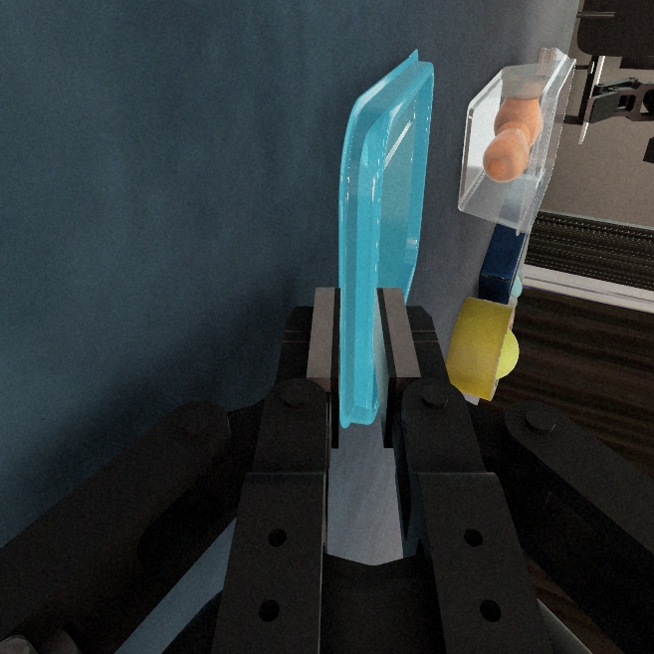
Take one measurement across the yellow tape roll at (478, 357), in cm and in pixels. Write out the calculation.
True span ≈ 9.9 cm
Opposite edges: (466, 393), (489, 301)
Span in the image = sqrt((489 - 466)^2 + (393 - 301)^2) = 95 px
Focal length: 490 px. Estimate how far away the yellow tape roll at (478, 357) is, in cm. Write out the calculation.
Distance from the camera = focal length * true span / span in the image = 490 * 9.9 / 95 = 51.1 cm
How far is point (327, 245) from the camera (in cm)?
19.0
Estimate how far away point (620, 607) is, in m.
0.08
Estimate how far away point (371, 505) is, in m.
0.35
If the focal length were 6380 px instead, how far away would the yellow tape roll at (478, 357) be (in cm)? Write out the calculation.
Distance from the camera = focal length * true span / span in the image = 6380 * 9.9 / 95 = 664.9 cm
